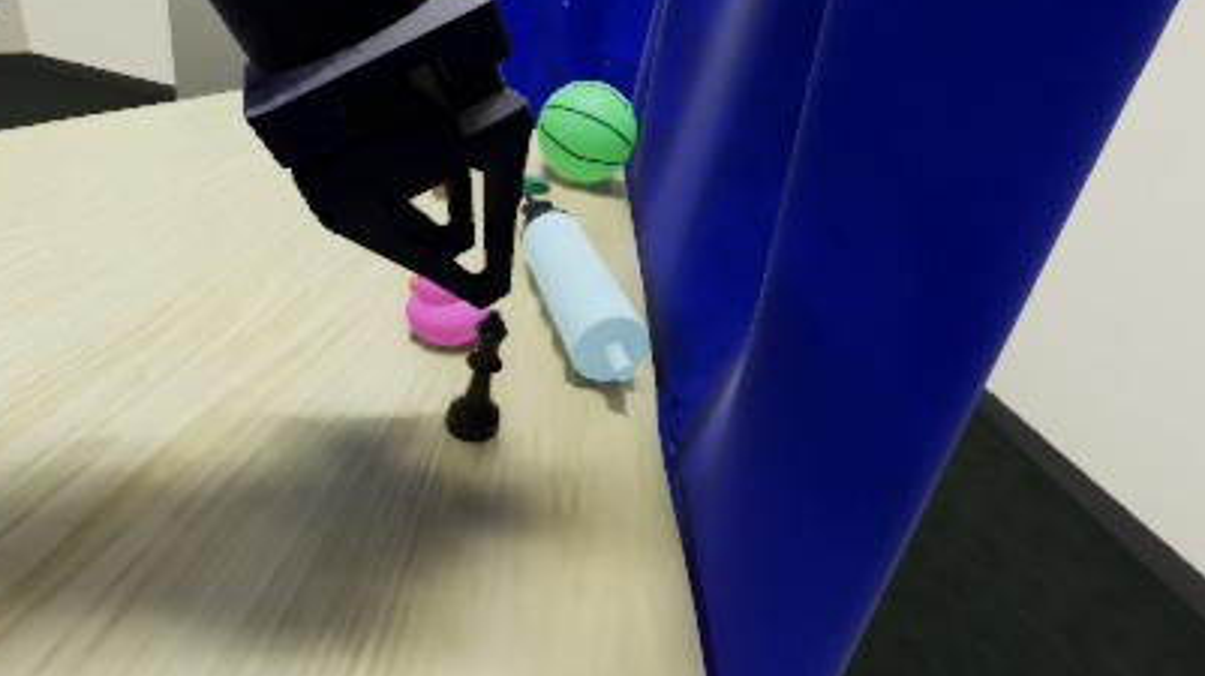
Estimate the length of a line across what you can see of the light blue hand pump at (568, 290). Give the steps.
Physical size ≈ 4.6 cm
Opposite edges: (547, 305), (605, 267)
Size in the image = √((605 − 547)² + (305 − 267)²) = 69 px
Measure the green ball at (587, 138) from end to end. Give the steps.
Physical size ≈ 12.8 cm
Opposite edges: (587, 81), (587, 182)
Size in the image = 182 − 81 = 101 px
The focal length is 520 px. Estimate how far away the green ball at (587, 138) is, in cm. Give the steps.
Distance from the camera = focal length × physical size / size in the image = 520 × 12.8 / 101 = 65.9 cm
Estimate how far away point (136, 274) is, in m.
0.312
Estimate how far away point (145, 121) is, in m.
0.560
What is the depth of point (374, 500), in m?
0.212
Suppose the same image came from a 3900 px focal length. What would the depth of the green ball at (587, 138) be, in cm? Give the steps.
Distance from the camera = focal length × physical size / size in the image = 3900 × 12.8 / 101 = 494.3 cm
